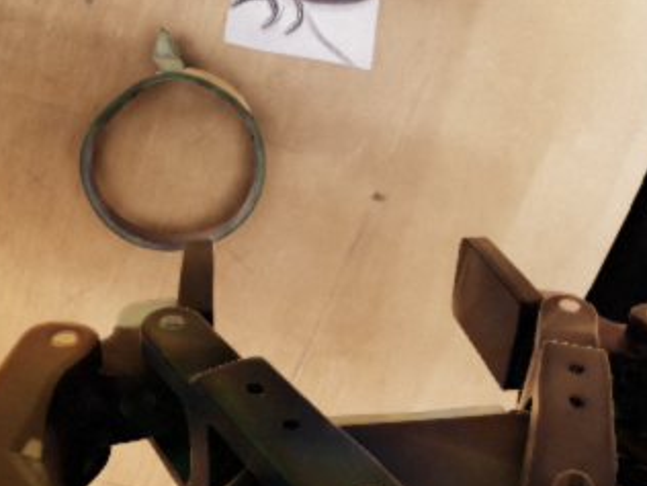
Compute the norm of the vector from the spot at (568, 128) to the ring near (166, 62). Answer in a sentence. They're about 21.0 centimetres apart.
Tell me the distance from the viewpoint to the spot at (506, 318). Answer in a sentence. The spot at (506, 318) sits about 14.2 centimetres away.
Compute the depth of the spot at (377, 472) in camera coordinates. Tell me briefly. Close to 7.7 centimetres.
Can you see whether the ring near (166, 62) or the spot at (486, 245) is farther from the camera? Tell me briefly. The ring near (166, 62).
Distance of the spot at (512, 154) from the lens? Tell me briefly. Around 34.1 centimetres.
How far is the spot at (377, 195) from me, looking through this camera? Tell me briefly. Roughly 33.7 centimetres from the viewpoint.
